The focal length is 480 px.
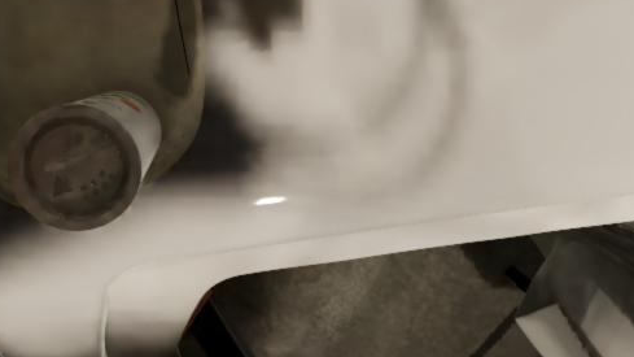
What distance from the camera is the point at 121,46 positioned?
8.71 inches

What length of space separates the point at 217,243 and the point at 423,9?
0.169m

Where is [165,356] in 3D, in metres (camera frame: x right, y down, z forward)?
(-0.114, 0.132, 0.359)

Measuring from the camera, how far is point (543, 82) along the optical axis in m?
0.285

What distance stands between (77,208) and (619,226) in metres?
0.645

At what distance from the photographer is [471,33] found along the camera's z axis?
0.878ft

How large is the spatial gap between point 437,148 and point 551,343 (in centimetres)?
63.4

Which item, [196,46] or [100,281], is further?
[100,281]

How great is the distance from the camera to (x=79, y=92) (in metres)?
0.222

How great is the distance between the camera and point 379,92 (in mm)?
264

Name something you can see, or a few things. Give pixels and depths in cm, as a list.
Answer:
- salt container [56,151]: 14.7 cm

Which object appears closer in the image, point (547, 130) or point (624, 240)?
point (547, 130)

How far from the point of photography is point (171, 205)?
0.253 metres

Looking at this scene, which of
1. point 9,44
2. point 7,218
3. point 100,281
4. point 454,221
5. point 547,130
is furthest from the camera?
point 454,221

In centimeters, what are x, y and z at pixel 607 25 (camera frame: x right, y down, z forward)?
(16.0, -8.6, 28.5)

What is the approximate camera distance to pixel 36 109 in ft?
0.719

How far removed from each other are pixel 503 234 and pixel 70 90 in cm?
29.1

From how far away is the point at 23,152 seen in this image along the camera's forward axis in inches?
5.71
